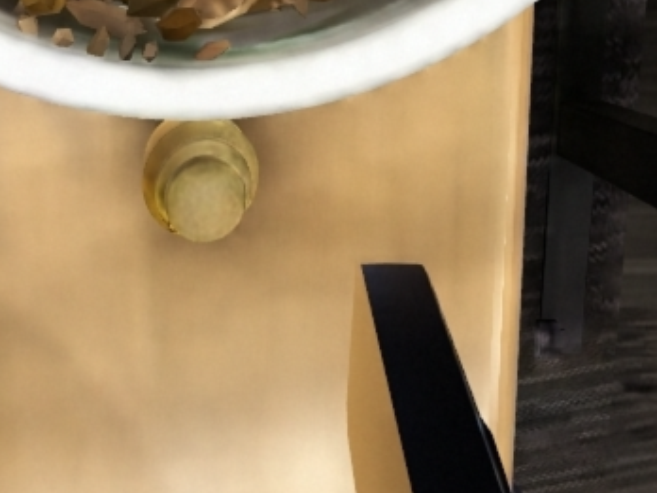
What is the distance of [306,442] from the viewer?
13.2 centimetres

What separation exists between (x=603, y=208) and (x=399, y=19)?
1.162 meters

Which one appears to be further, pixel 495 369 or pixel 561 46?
pixel 561 46

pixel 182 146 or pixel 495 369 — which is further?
pixel 495 369

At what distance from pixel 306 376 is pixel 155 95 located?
0.075 meters

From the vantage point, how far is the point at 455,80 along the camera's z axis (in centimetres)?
11.9

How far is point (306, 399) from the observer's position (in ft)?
0.426

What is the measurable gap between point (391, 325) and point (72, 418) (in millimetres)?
74

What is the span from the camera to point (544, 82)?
1.120 metres

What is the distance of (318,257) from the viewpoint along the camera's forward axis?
124 mm

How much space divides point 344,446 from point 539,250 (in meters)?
1.080

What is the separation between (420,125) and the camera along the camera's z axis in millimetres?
120

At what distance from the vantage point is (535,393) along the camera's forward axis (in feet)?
4.032

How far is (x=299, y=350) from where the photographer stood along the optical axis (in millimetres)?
127

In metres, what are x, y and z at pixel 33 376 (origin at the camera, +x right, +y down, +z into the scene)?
(-0.043, 0.019, 0.125)

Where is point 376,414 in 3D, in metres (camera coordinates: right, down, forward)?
(0.004, 0.013, 0.070)
